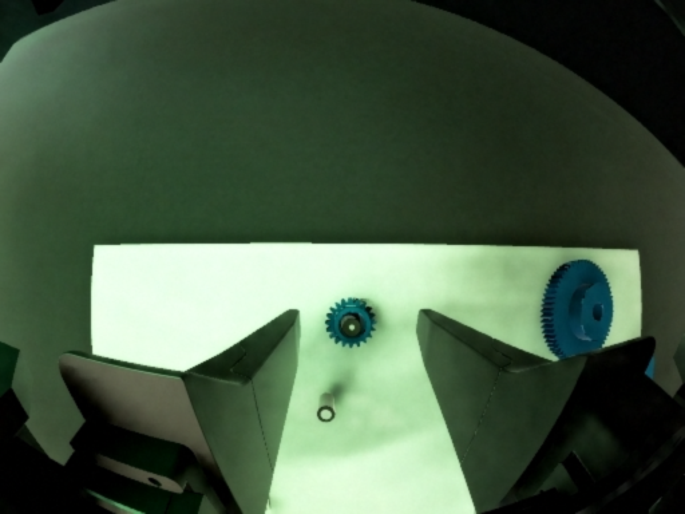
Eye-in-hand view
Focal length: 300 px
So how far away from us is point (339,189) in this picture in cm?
15.2 centimeters.

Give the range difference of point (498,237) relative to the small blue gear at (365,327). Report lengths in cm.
3.6 centimeters.

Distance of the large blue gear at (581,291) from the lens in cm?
12.8 centimeters.

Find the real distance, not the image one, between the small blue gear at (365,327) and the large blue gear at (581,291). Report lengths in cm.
12.5 centimeters.

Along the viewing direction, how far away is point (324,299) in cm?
13.8 centimeters.

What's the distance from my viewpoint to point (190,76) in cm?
16.0 centimeters.

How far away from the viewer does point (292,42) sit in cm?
16.6 centimeters.

